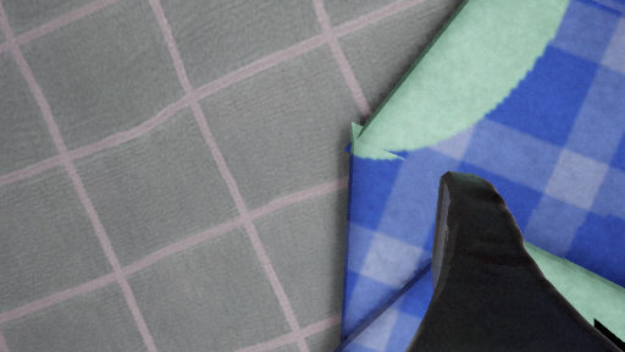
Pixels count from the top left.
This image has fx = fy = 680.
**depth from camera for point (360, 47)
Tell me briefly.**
The camera's distance to point (360, 47) comes out to 0.204 m.

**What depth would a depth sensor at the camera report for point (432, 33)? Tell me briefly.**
The distance from the camera to point (432, 33) is 0.202 m.

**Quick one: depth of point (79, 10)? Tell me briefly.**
The camera's distance to point (79, 10) comes out to 0.212 m.

